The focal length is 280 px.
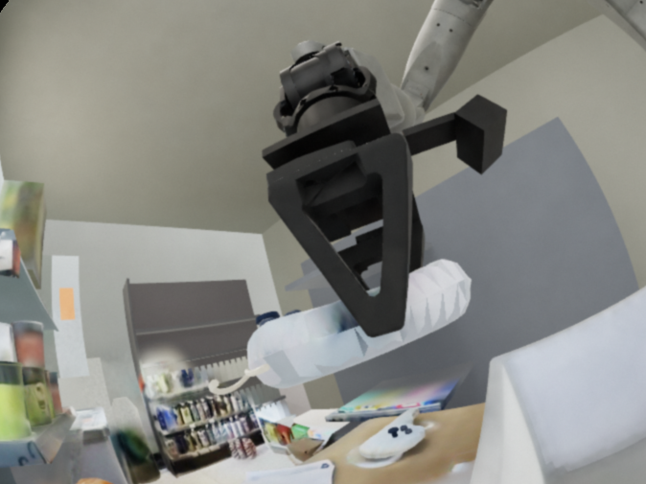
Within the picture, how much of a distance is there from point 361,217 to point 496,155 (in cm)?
10.6

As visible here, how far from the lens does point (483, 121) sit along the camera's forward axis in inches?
5.11

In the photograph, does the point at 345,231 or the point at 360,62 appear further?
the point at 360,62

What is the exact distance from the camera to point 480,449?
7.5 cm

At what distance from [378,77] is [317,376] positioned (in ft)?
0.968

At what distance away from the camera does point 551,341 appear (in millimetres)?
153

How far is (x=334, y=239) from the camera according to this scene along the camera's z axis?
18.5 cm

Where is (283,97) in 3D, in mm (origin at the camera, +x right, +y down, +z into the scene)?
(-35, -124, 221)

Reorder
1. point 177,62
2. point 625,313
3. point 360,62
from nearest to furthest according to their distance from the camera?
1. point 625,313
2. point 360,62
3. point 177,62

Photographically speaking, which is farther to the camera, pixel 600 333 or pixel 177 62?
pixel 177 62

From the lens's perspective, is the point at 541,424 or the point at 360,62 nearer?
the point at 541,424

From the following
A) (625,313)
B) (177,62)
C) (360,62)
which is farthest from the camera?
(177,62)

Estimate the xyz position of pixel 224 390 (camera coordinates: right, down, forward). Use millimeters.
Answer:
(-45, 66, 110)

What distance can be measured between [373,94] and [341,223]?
0.335 ft

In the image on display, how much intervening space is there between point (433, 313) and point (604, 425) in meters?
0.192

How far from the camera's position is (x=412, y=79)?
553mm

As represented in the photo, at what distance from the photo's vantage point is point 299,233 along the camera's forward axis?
0.120 metres

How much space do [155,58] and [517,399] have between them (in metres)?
2.057

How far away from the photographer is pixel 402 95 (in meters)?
0.373

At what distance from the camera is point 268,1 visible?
3.939 ft

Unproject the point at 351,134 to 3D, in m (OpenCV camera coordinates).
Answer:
(0.014, -0.055, 0.137)

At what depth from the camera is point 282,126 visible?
209 mm

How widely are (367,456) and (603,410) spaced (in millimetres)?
281
